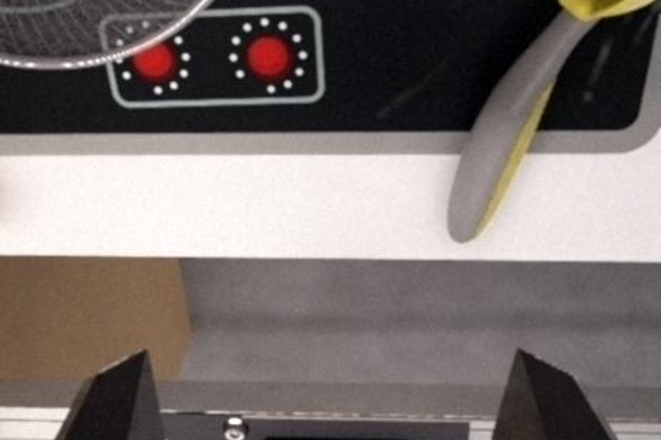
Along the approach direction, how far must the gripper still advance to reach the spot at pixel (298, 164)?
15.3 centimeters.
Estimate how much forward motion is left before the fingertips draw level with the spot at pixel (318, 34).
15.6 centimeters.
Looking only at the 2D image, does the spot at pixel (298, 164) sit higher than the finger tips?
Yes.
